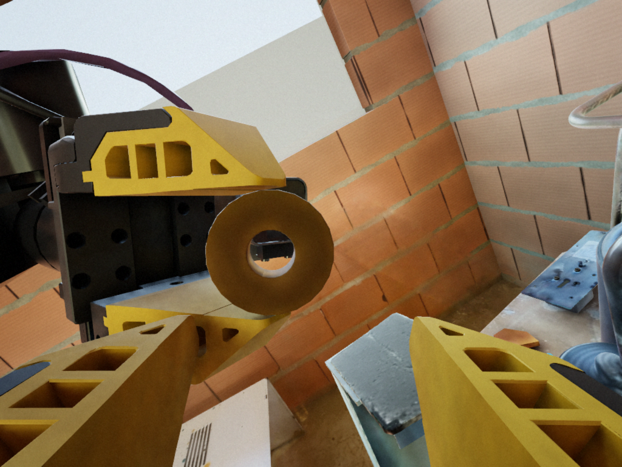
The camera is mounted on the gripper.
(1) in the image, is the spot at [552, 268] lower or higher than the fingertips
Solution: Higher
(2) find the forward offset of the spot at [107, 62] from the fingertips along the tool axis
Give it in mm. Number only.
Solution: 129
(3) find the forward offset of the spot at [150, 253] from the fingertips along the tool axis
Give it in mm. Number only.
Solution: 49
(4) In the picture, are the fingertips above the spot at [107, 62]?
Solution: No
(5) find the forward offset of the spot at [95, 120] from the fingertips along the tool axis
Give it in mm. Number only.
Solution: 34
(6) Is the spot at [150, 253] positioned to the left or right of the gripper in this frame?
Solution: left
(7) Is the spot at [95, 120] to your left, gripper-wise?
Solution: Yes
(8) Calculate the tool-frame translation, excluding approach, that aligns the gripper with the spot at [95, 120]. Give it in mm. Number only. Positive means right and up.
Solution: [-69, 57]
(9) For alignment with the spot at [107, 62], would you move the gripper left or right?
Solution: left
